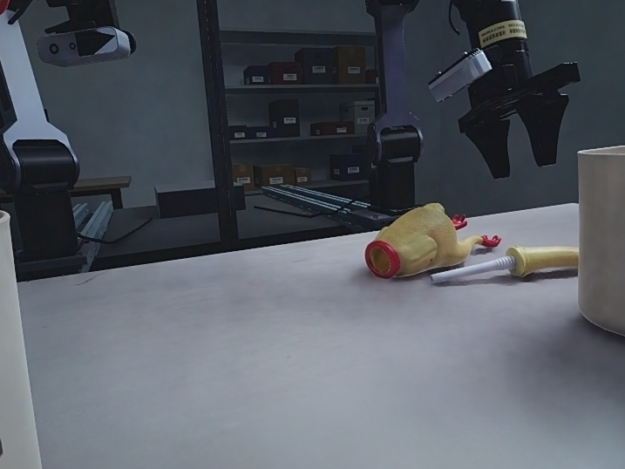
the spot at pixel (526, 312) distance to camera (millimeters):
404
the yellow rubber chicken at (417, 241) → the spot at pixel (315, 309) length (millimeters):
162
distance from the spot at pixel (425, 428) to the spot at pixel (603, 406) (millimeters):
113
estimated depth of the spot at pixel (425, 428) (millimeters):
251
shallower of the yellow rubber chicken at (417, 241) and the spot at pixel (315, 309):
spot at pixel (315, 309)
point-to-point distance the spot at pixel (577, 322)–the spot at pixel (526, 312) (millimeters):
41
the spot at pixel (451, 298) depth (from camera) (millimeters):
446
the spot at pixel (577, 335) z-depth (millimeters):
356
